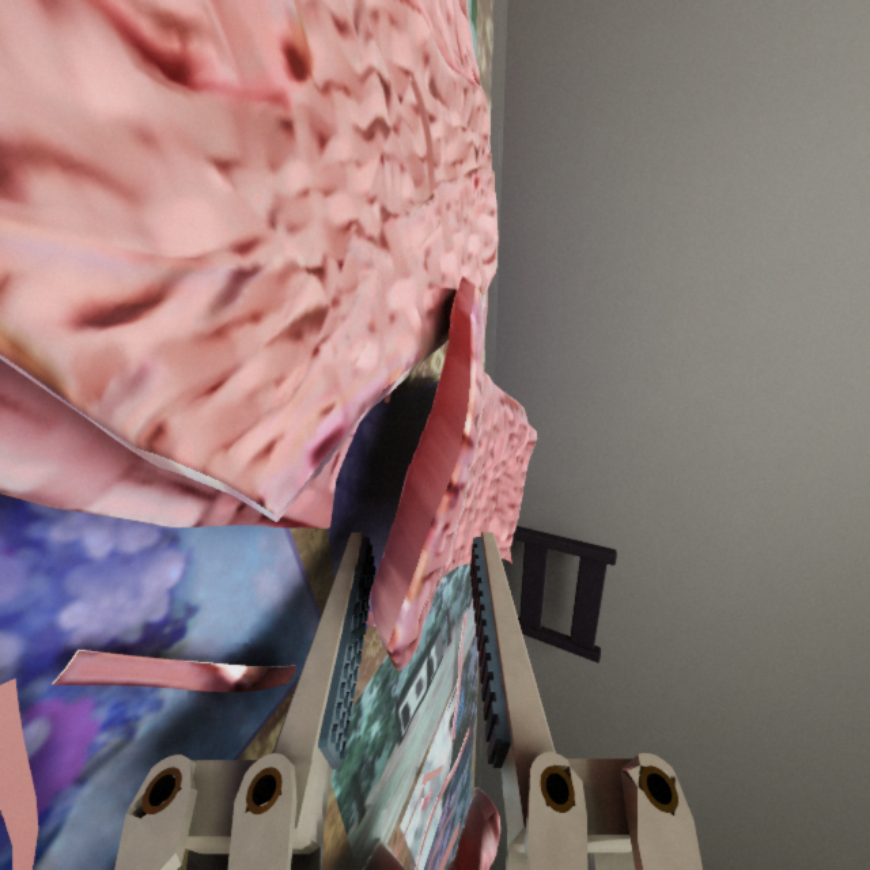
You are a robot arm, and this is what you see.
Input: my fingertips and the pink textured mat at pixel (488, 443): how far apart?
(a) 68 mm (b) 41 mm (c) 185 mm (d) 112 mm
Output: (a) 68 mm
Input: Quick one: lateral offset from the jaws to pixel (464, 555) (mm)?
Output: 19 mm right
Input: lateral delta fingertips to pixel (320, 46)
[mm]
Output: 14 mm left
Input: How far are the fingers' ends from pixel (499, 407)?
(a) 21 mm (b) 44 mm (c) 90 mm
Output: (c) 90 mm
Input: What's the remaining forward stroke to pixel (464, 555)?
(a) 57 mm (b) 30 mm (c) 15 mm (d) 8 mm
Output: (b) 30 mm
